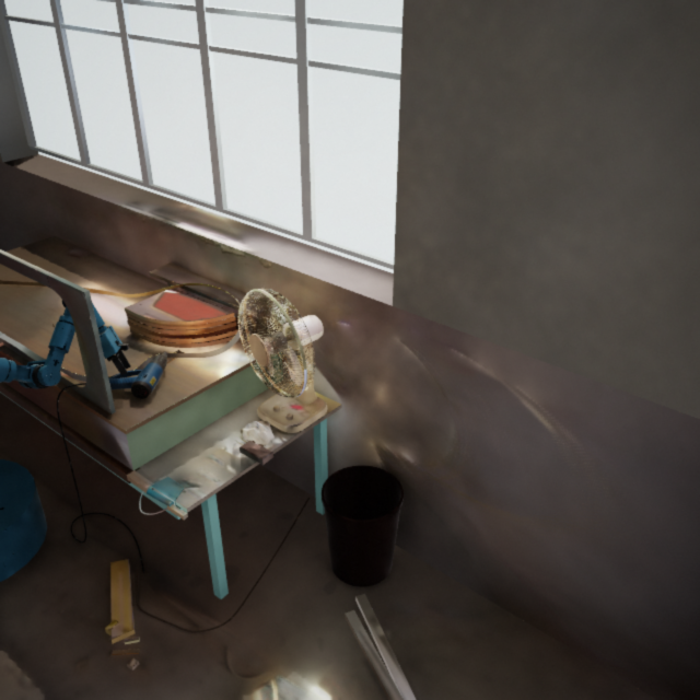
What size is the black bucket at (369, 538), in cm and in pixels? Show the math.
Real size ≈ 48.3 cm
Opposite edges: (362, 465), (362, 587)
Apparent size = 587 − 465 = 122 px
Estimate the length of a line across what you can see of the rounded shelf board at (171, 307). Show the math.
Real size ≈ 43.8 cm
Opposite edges: (134, 303), (233, 314)
Apparent size = √((233 − 134)² + (314 − 303)²) = 100 px
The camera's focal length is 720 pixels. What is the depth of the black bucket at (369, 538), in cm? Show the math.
Depth = focal length × real size / apparent size = 720 × 48.3 / 122 = 285.0 cm
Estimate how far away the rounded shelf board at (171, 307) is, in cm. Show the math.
Depth = focal length × real size / apparent size = 720 × 43.8 / 100 = 315.4 cm
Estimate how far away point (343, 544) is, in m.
2.772
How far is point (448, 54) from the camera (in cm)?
200.3
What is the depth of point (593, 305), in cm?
202.9
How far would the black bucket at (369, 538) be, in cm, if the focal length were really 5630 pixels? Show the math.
Depth = focal length × real size / apparent size = 5630 × 48.3 / 122 = 2228.9 cm
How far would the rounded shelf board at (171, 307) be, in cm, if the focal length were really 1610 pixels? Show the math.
Depth = focal length × real size / apparent size = 1610 × 43.8 / 100 = 705.2 cm
